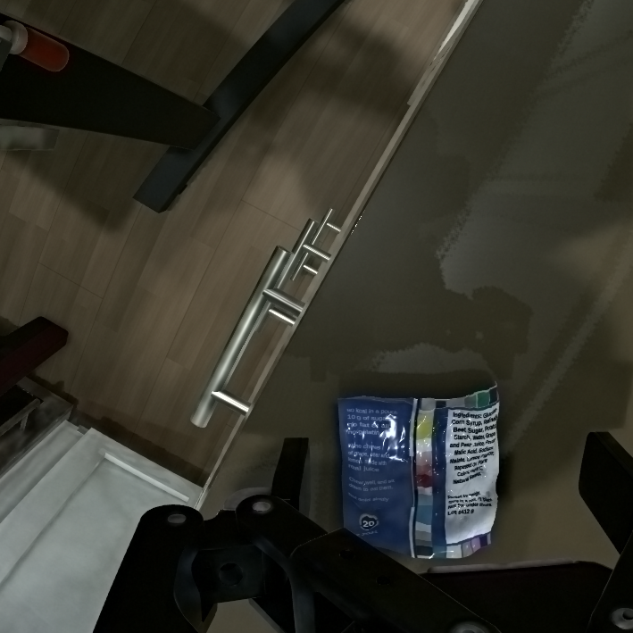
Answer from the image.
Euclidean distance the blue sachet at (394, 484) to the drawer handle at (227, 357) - 15.7 cm
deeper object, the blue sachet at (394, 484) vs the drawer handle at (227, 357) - the drawer handle
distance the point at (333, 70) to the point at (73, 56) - 71.7 cm
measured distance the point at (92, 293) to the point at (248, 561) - 116.6 cm
